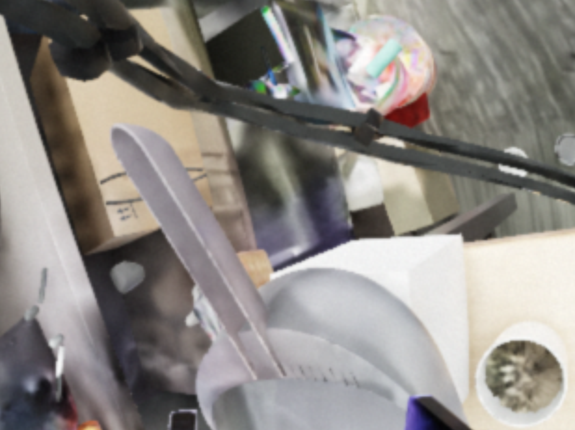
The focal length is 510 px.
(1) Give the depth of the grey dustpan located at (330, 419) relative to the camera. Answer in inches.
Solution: 14.9 in.
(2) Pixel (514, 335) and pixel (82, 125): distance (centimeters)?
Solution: 65.2 cm.
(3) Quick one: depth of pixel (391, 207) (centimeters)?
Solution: 128.4 cm.
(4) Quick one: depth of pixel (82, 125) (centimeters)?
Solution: 72.9 cm.
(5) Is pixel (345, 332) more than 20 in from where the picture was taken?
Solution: No.
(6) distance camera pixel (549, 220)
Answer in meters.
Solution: 1.303 m.
